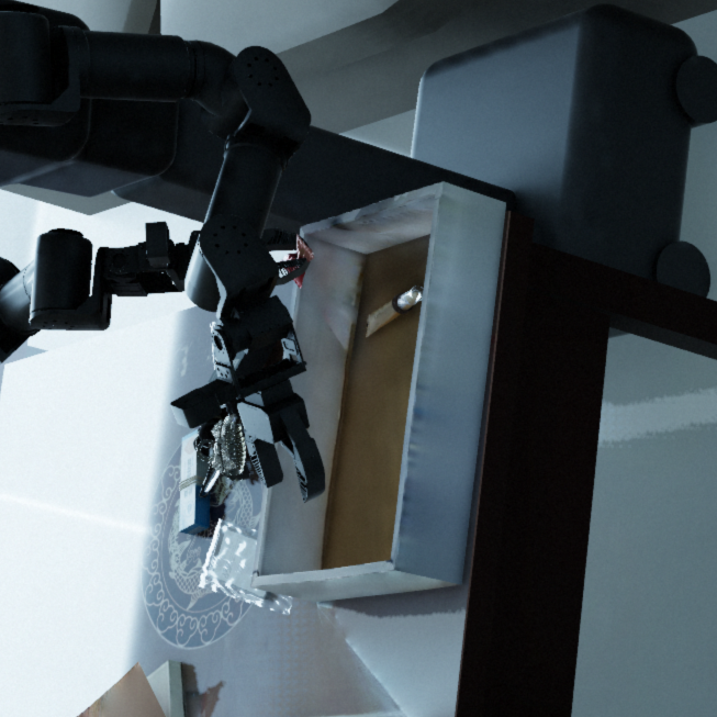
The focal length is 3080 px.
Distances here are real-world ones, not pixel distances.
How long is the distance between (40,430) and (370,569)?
1.22m

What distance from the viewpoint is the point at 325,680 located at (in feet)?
13.33

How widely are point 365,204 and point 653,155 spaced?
1.419ft

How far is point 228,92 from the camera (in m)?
3.90

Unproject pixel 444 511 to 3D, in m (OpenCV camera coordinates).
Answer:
(0.107, 0.191, 3.856)

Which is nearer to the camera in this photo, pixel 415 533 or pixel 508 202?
pixel 415 533

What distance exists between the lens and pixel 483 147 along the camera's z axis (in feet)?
14.88

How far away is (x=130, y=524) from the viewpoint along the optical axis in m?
4.61

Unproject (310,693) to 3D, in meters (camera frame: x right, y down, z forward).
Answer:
(-0.064, 0.445, 4.087)

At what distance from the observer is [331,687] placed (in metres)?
4.05

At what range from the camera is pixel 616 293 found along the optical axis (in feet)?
13.41

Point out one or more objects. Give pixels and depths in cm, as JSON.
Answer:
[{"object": "slim tube", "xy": [396, 304], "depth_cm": 408.0}]

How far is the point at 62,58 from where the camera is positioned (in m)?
3.84

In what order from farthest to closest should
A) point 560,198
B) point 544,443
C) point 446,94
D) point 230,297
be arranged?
point 446,94, point 560,198, point 544,443, point 230,297

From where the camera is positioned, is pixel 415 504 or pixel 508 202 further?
pixel 508 202

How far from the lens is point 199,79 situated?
3.91 m

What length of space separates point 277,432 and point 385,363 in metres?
0.36

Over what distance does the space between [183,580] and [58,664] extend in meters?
0.36
